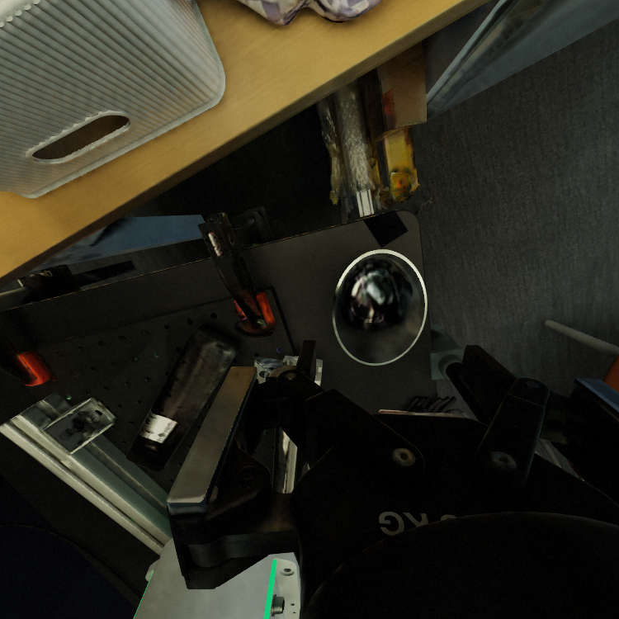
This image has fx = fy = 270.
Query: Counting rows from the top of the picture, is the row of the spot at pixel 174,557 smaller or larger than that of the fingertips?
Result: larger
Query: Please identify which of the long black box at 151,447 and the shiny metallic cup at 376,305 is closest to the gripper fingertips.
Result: shiny metallic cup
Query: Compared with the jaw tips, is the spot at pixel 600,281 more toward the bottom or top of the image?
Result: top
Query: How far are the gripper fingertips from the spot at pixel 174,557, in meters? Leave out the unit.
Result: 0.327
